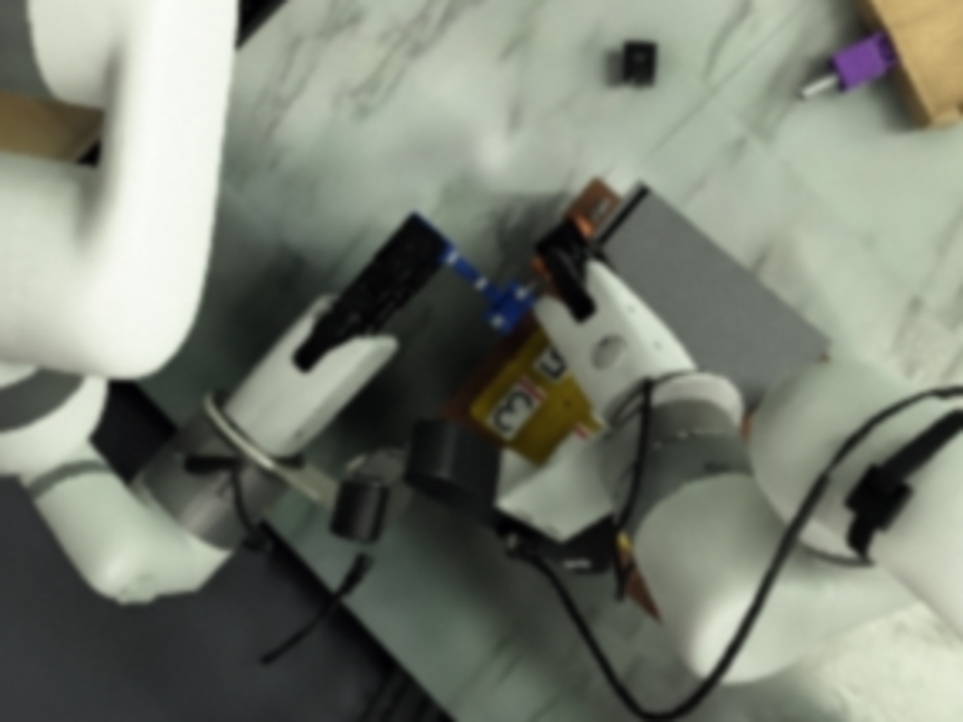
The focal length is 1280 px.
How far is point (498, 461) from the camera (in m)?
0.70
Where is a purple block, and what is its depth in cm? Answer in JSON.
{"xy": [864, 62], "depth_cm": 91.3}
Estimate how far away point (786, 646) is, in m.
0.60
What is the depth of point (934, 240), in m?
0.94
